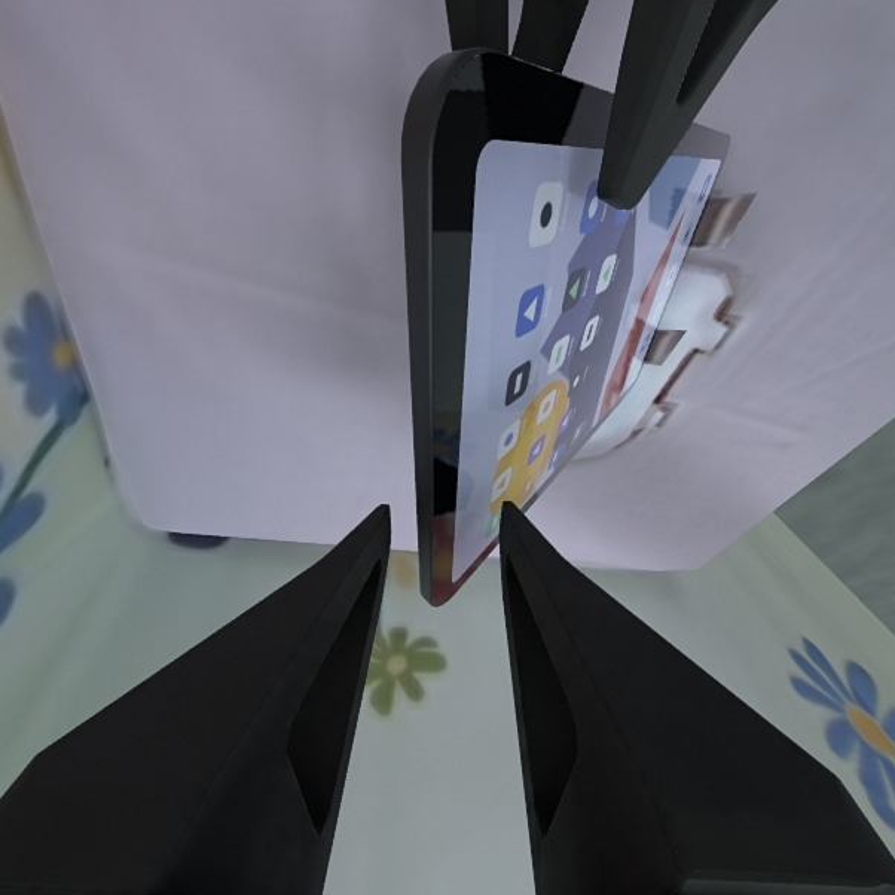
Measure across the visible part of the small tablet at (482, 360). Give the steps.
Actual size ≈ 10.1 cm
Endpoints: (417, 540), (584, 82)
Size in the image = sqrt((584 - 417)^2 + (540 - 82)^2) = 487 px
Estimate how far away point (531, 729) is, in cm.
7.2
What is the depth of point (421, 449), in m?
0.07
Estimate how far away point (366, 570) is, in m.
0.08
